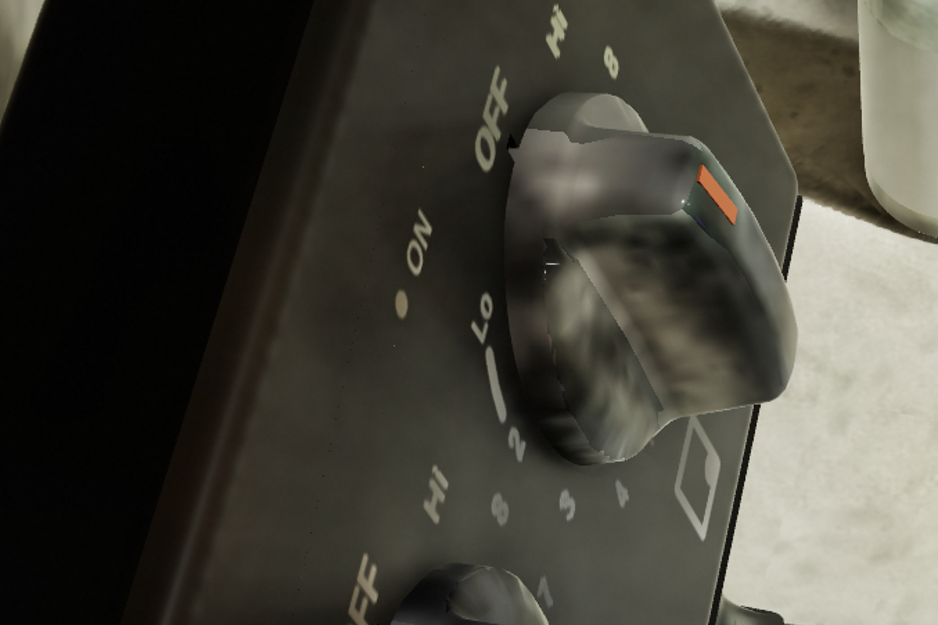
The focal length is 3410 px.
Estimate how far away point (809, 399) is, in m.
0.765
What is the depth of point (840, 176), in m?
0.797
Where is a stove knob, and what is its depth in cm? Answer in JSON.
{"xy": [628, 218], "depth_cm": 43.5}
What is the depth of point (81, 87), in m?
0.398
